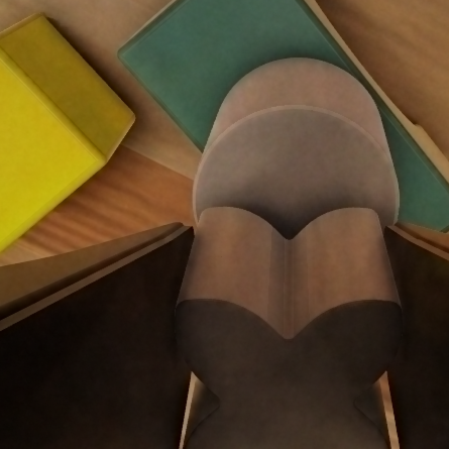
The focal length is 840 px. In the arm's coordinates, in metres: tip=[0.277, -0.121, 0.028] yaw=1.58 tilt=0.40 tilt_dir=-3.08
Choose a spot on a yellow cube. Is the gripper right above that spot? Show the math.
Yellow cube: pixel (39, 129)
Going straight down, the gripper lands at: (285, 219)
Gap right in the picture ≈ -0.043 m
Gap up in the picture ≈ 0.002 m
Picture right, in the arm's axes = (cos(yaw), sin(yaw)) = (cos(1.58), sin(1.58)) = (-0.009, 1.000)
Picture up, in the arm's axes = (-sin(yaw), cos(yaw)) = (-1.000, -0.009)
Move = gap right × picture right + gap up × picture up = -0.043 × (-0.009, 1.000) + 0.002 × (-1.000, -0.009) = (-0.002, -0.043) m
Target = tip + move = (0.277, -0.121) + (-0.002, -0.043) = (0.275, -0.164) m
Length of the move = √((-0.002)² + (-0.043)²) = 0.043 m
Lined up (within 0.02 m)? 0.043 ≥ 0.02, so no
